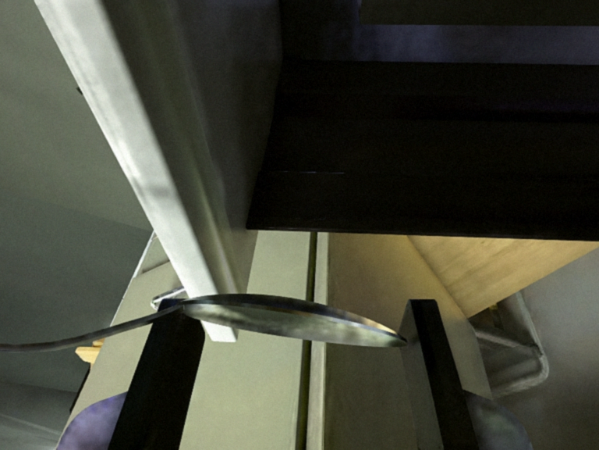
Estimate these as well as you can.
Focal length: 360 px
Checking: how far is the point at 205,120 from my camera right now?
The camera is 14.6 centimetres from the point at 205,120.
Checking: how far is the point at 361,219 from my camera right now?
The camera is 22.3 centimetres from the point at 361,219.
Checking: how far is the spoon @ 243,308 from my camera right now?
The camera is 10.0 centimetres from the spoon @ 243,308.
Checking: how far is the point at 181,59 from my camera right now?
The camera is 12.0 centimetres from the point at 181,59.
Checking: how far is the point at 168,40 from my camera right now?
The camera is 11.0 centimetres from the point at 168,40.
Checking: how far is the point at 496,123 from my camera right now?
The camera is 29.8 centimetres from the point at 496,123.
